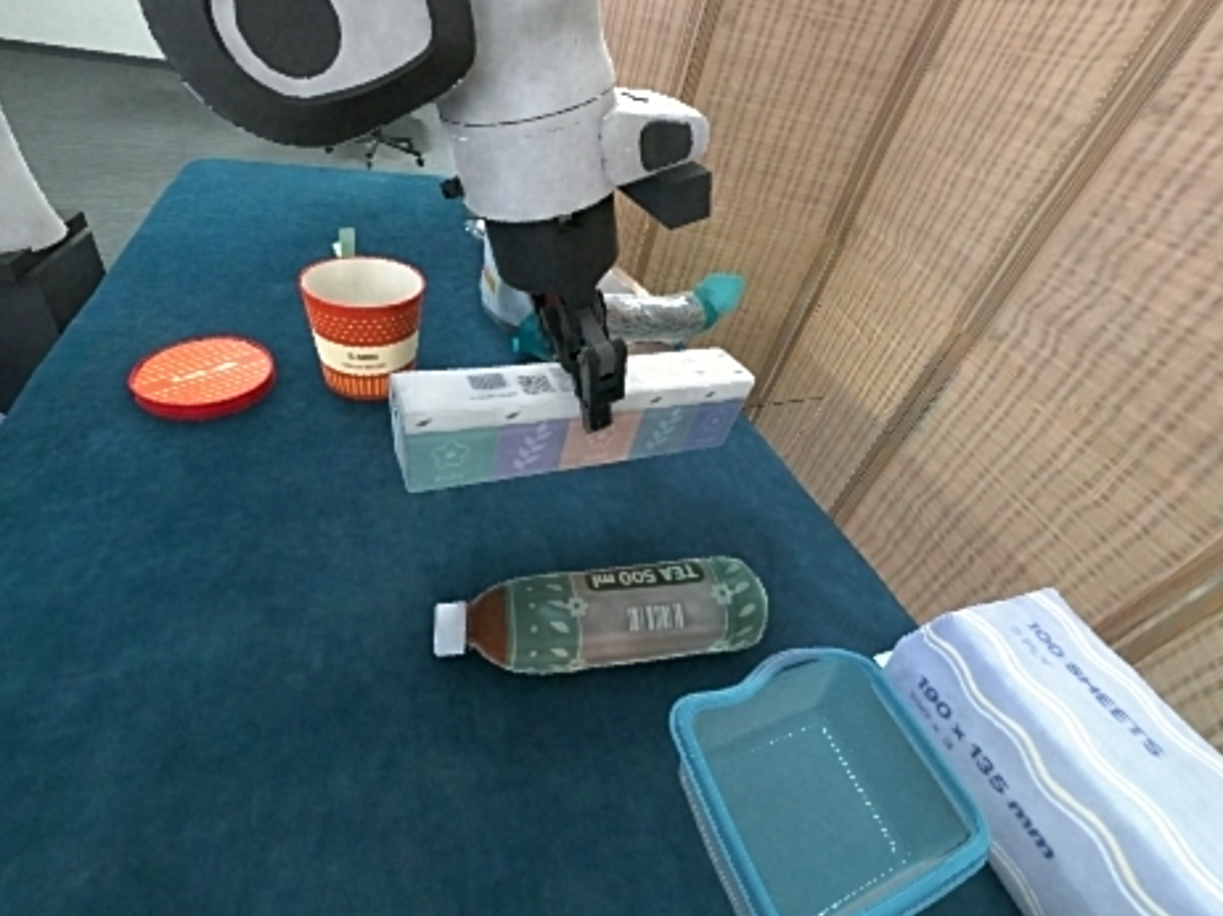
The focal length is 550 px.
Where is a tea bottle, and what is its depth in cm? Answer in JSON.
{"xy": [671, 607], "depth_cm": 36.6}
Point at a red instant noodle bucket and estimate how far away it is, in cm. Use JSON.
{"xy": [371, 313], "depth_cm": 49.5}
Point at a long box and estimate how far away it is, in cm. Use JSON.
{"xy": [453, 430], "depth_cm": 35.4}
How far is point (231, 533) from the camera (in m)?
0.41
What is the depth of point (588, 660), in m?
0.35
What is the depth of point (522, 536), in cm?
45.7
